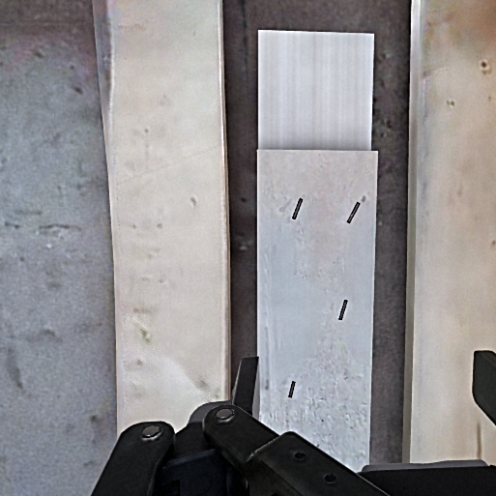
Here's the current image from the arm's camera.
What's the tool-frame vertical offset between the gripper's line and point x=27, y=420 in cm?
Answer: Down 11.4 cm.
Side offset from my fingertips to point x=27, y=420 in cm?
Answer: Left 24.4 cm.
how far ahead along the gripper direction is point x=27, y=420
I need it in cm.
Answer: 14.6 cm.
